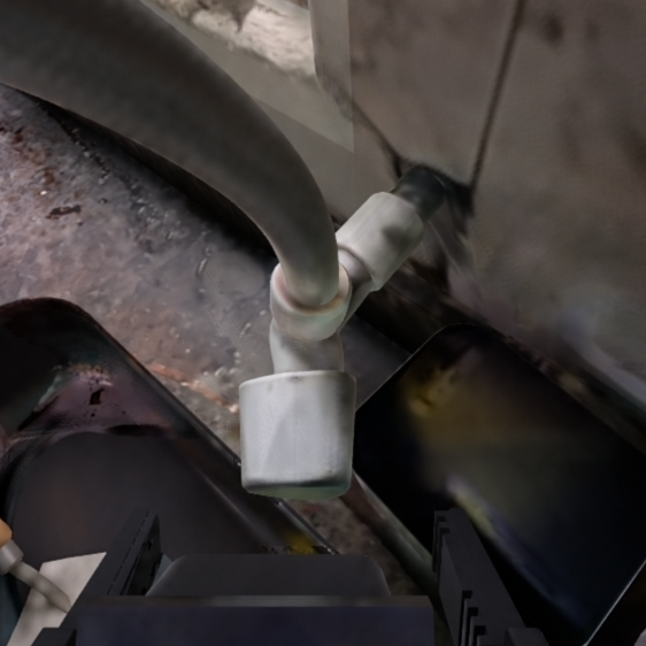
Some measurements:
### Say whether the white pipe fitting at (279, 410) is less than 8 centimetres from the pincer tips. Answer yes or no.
yes

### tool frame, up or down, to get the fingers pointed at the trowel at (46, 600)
down

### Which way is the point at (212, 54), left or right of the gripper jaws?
left

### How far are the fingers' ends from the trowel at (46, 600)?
41.0 centimetres

